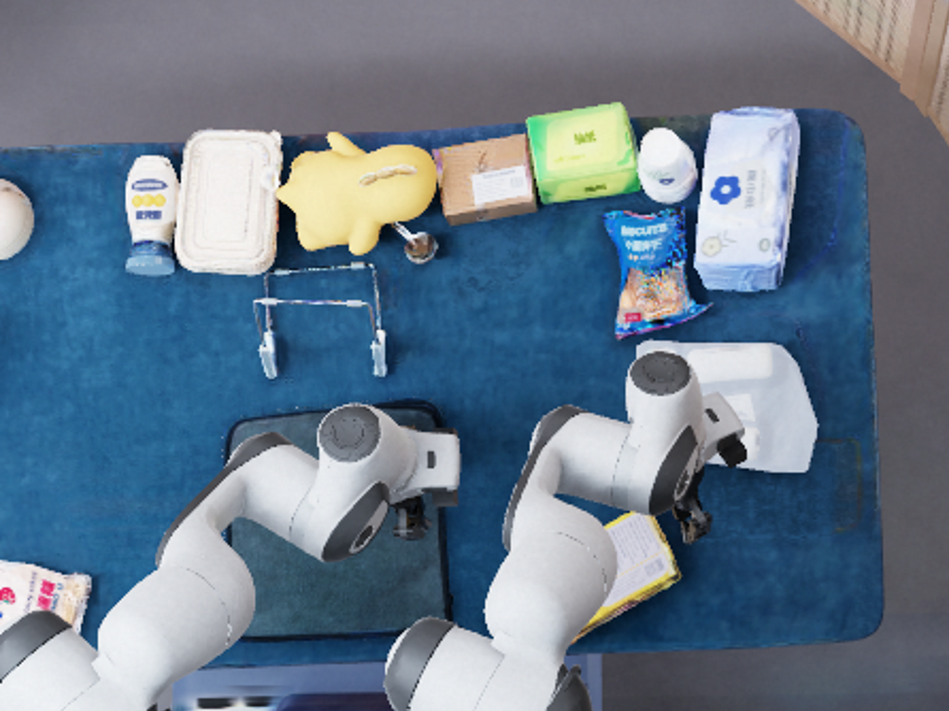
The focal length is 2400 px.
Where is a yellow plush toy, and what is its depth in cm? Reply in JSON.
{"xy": [339, 182], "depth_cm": 310.8}
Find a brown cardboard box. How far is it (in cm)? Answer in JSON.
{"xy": [498, 173], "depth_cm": 314.8}
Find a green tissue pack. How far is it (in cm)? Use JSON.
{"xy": [590, 160], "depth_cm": 313.5}
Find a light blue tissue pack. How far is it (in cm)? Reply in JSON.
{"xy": [747, 245], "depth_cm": 308.7}
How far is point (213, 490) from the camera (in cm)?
265.4
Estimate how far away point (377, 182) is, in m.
3.093
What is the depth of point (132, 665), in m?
2.426
